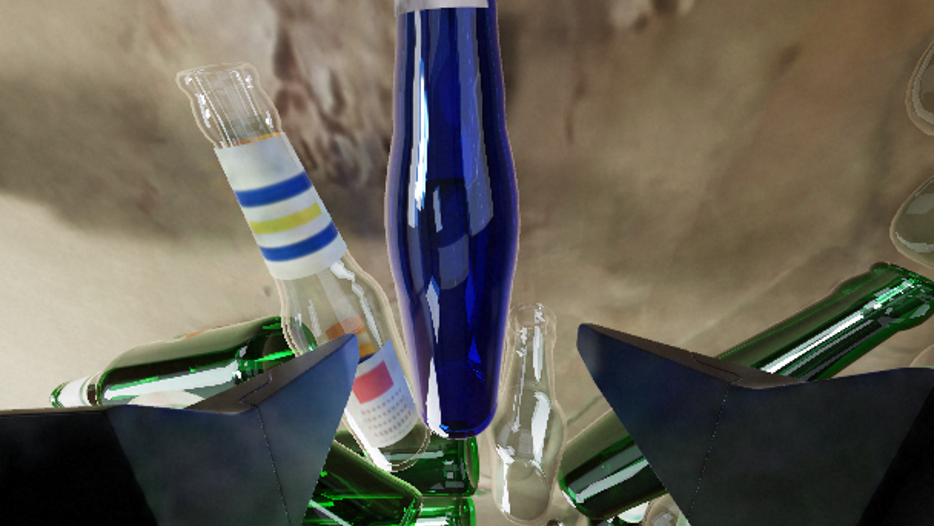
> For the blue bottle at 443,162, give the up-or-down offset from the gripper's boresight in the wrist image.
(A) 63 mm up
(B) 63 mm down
(A)
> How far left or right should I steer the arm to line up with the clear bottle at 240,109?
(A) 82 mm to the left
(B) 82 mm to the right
(A)
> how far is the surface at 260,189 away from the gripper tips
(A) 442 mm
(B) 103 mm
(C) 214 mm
(B)
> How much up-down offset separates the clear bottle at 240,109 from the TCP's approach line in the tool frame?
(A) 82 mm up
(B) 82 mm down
(A)
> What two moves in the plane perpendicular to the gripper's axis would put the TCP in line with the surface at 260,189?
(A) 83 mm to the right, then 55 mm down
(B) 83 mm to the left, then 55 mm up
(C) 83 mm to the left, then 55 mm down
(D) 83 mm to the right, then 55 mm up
(B)
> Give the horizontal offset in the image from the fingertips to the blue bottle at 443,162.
9 mm to the left
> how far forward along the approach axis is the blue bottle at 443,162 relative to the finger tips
7 mm
